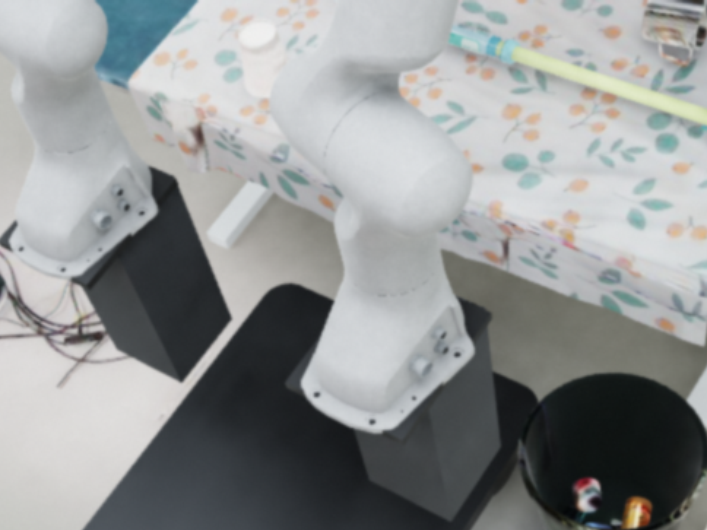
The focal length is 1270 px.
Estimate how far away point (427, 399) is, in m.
1.502
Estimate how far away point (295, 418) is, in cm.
219.2
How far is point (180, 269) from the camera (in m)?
1.896
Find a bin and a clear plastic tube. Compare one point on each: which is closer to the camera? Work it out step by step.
Bin: at (660, 447), depth ≈ 202.2 cm
Clear plastic tube: at (481, 40), depth ≈ 174.4 cm
Comparison: 174.4 < 202.2
Answer: clear plastic tube
